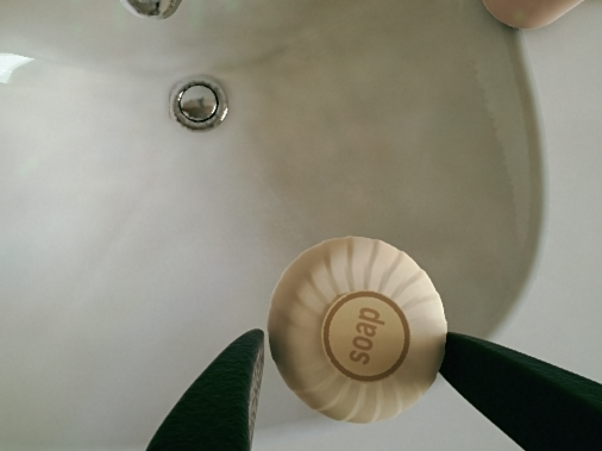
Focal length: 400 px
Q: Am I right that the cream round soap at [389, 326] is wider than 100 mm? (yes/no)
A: no
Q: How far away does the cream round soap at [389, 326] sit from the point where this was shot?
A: 129 mm
